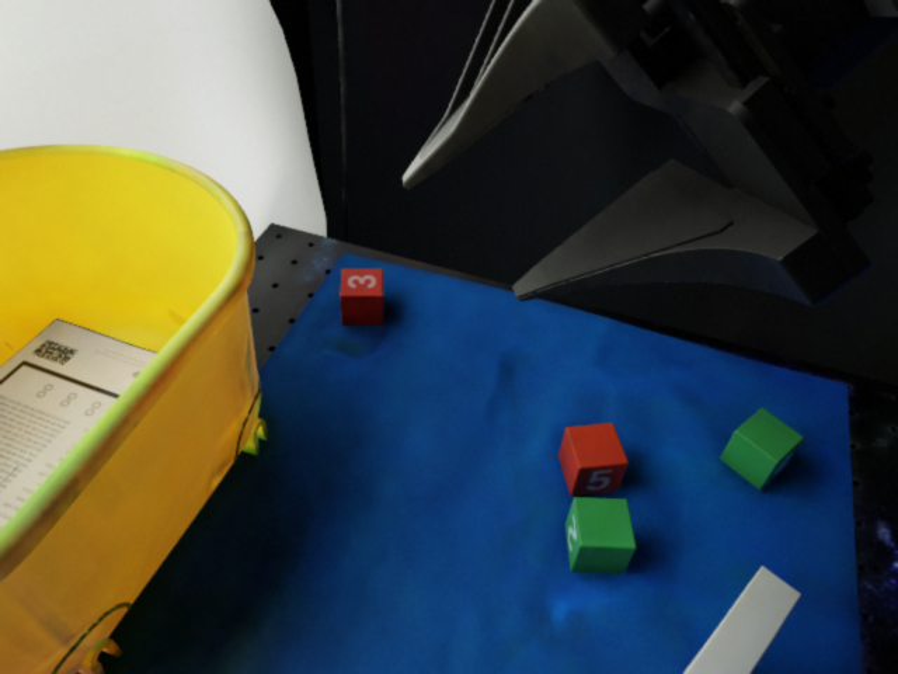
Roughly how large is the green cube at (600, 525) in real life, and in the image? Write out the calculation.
Real span ~ 4.0 cm
Edges: (600, 498), (600, 572)
Span in pixels = 572 - 498 = 74 px
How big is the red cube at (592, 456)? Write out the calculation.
Real span ~ 4.0 cm
Edges: (589, 425), (597, 492)
Span in pixels = sqrt((597 - 589)**2 + (492 - 425)**2) = 67 px
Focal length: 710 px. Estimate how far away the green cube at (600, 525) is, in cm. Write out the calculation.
Depth = focal length * real span / span in pixels = 710 * 4.0 / 74 = 38.4 cm
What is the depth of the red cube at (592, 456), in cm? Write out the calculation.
Depth = focal length * real span / span in pixels = 710 * 4.0 / 67 = 42.4 cm
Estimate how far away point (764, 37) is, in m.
0.16
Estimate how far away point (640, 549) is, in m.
0.40
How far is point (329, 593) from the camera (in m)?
0.38
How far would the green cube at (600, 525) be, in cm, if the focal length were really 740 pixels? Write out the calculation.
Depth = focal length * real span / span in pixels = 740 * 4.0 / 74 = 40.0 cm
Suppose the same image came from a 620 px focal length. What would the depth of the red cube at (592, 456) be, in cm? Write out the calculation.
Depth = focal length * real span / span in pixels = 620 * 4.0 / 67 = 37.0 cm
